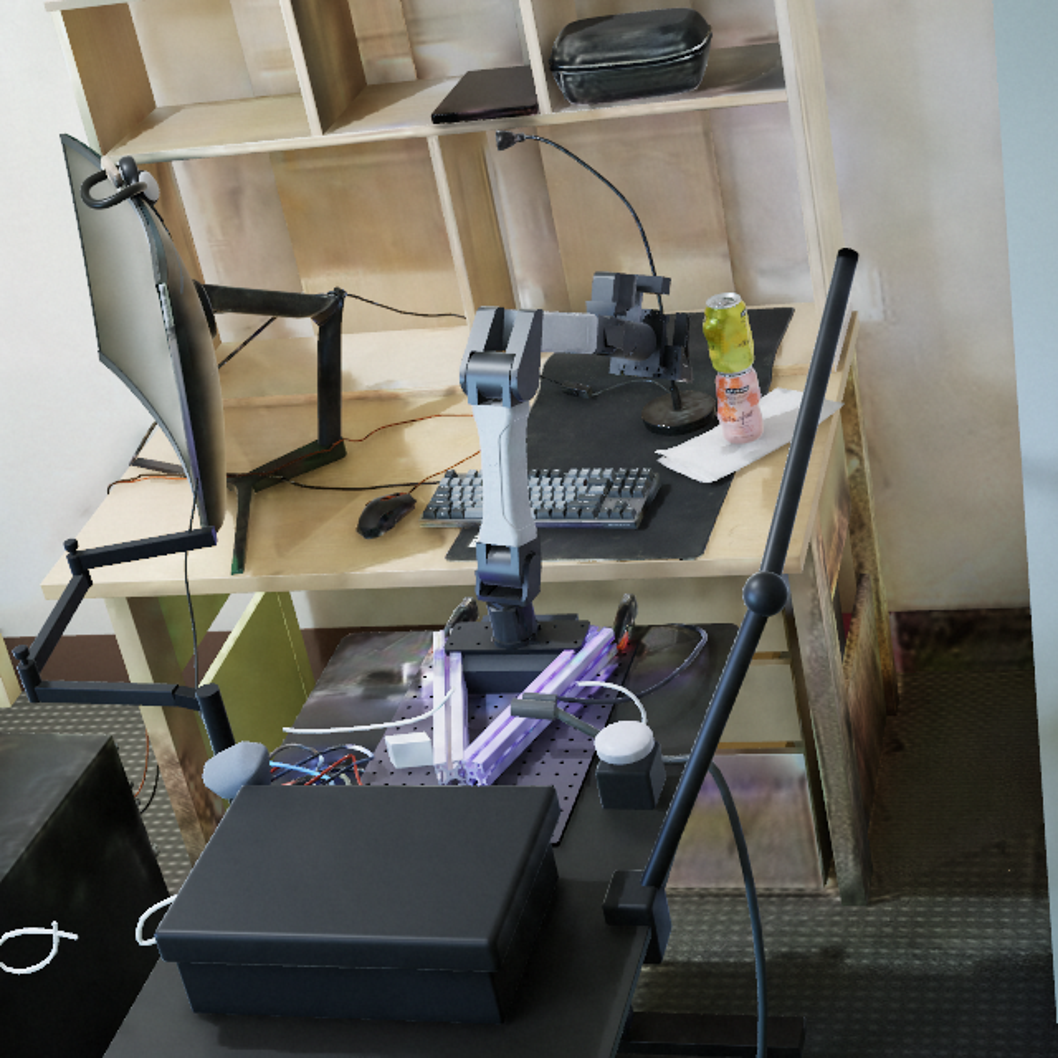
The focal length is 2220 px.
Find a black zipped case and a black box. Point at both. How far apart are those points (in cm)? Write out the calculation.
Black zipped case: at (657, 57), depth ≈ 346.1 cm
Black box: at (351, 903), depth ≈ 248.0 cm
Gap across the image ≈ 122.2 cm
Depth gap = 346.1 - 248.0 = 98.1 cm
Distance = sqrt(gap across the image^2 + depth gap^2) = sqrt(122.2^2 + 98.1^2) = 156.7 cm
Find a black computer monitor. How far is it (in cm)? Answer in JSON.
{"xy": [142, 313], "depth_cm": 355.5}
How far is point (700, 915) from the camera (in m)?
3.743
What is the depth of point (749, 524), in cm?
328.5
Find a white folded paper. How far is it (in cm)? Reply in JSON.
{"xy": [710, 467], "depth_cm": 343.4}
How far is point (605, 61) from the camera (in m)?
3.483
